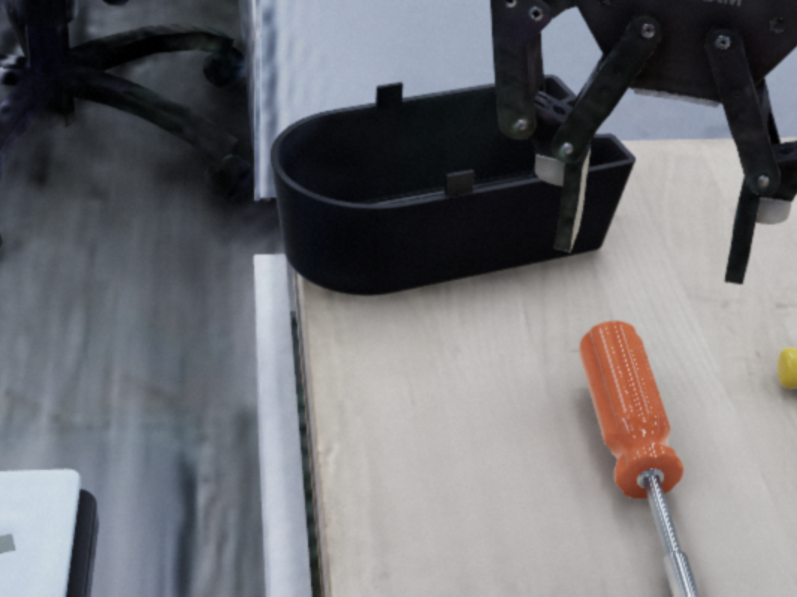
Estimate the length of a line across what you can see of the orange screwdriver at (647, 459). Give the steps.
Physical span ~ 2.6 cm
Endpoints: (614, 471), (674, 451)
Span in pixels = sqrt((674 - 614)**2 + (471 - 451)**2) = 63 px
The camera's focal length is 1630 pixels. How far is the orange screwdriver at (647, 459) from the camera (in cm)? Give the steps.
Depth = focal length * physical span / span in pixels = 1630 * 2.6 / 63 = 67.3 cm
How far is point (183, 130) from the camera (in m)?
2.38
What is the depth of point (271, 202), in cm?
242.8
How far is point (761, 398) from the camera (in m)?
0.76
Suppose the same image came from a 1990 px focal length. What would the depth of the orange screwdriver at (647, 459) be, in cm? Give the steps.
Depth = focal length * physical span / span in pixels = 1990 * 2.6 / 63 = 82.1 cm
